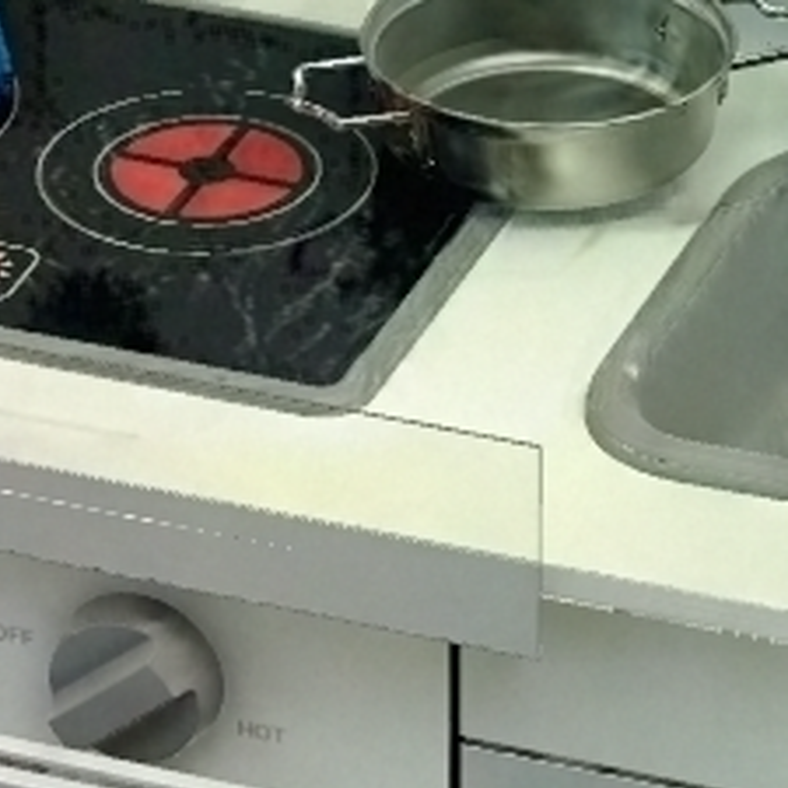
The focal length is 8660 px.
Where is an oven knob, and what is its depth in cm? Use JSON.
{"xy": [141, 653], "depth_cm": 221.7}
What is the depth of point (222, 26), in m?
2.396
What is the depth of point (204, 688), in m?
2.221
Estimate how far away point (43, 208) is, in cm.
231.3
